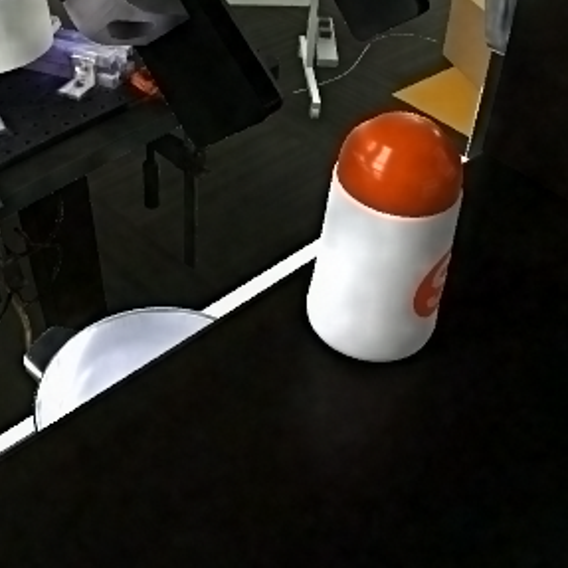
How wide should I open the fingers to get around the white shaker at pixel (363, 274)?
roughly 3.0 cm
